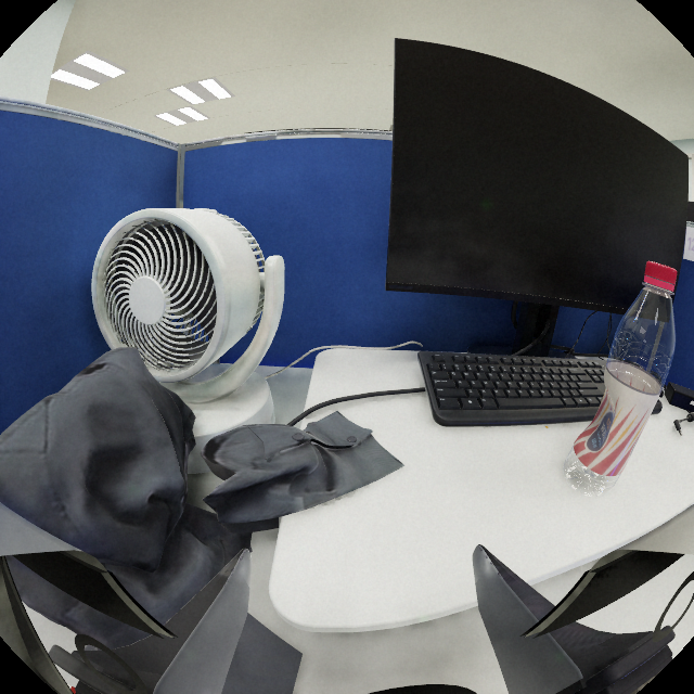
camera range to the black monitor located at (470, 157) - 33 cm
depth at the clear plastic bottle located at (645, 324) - 16 cm
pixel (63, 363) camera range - 27 cm
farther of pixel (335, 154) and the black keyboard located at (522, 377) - pixel (335, 154)
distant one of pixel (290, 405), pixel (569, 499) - pixel (290, 405)
